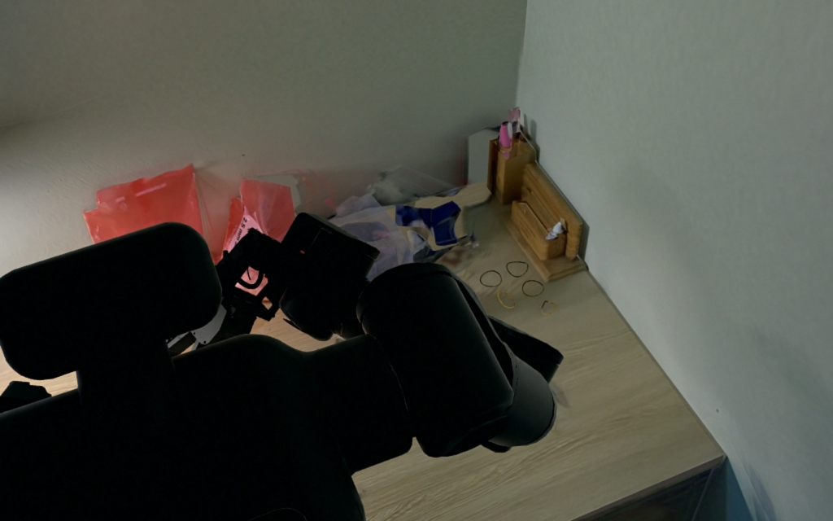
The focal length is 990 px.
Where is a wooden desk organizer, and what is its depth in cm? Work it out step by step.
Pixel: (547, 223)
Endpoints: (489, 143), (576, 272)
Apparent span = √((576 - 489)² + (272 - 143)²) = 156 px
Physical span ≈ 24.3 cm
Depth = focal length × physical span / apparent span = 990 × 24.3 / 156 = 154.2 cm
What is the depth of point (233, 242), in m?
1.420
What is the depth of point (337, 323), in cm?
115.3
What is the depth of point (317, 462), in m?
0.670
